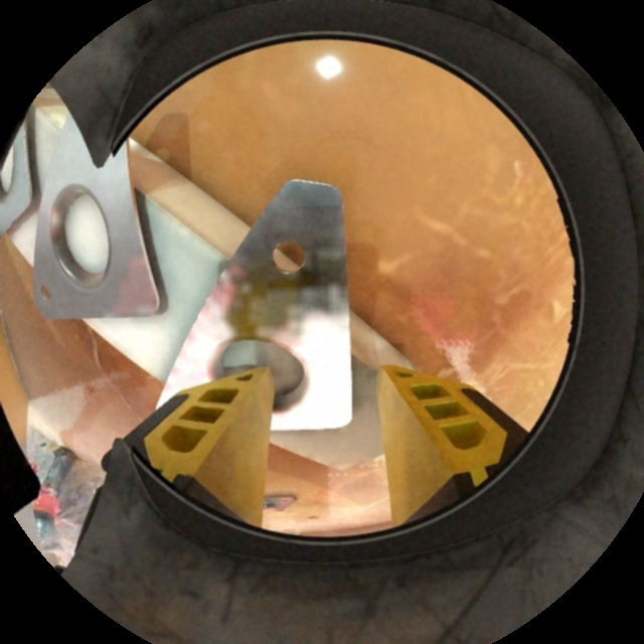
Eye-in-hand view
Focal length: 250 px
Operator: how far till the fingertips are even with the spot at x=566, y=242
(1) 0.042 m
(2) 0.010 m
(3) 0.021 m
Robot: 1
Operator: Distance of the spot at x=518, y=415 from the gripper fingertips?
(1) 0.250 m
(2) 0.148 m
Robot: 1
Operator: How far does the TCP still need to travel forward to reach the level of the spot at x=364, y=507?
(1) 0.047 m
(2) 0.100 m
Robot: 1
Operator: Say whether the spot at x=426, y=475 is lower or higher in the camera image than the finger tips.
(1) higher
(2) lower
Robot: 2
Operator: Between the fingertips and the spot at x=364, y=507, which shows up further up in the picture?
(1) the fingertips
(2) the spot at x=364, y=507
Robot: 1
